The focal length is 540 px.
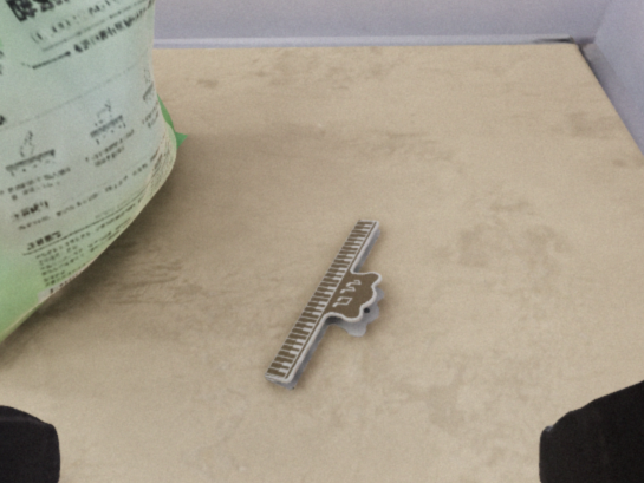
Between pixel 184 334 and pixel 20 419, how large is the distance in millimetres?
281

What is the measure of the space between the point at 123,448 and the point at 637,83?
1.905ft

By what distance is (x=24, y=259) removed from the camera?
0.308 m

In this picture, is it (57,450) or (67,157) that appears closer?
(57,450)

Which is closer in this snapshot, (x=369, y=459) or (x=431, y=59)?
(x=369, y=459)

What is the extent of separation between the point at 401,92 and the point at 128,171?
12.32 inches

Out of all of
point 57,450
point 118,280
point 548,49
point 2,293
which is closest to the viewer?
point 57,450

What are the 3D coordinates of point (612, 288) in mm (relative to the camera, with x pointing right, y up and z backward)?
(208, -34, -384)

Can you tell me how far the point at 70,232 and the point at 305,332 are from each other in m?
0.155

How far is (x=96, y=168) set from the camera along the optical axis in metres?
0.305

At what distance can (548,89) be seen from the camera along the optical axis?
1.793 feet

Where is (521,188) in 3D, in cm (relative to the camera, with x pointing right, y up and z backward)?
(16.8, 4.5, -45.2)

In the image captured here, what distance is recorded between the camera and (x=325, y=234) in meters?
0.421

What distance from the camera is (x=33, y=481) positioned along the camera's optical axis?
91mm

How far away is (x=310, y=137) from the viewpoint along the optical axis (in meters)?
0.499

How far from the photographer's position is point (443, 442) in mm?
314

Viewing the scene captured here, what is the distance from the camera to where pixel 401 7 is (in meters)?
0.614
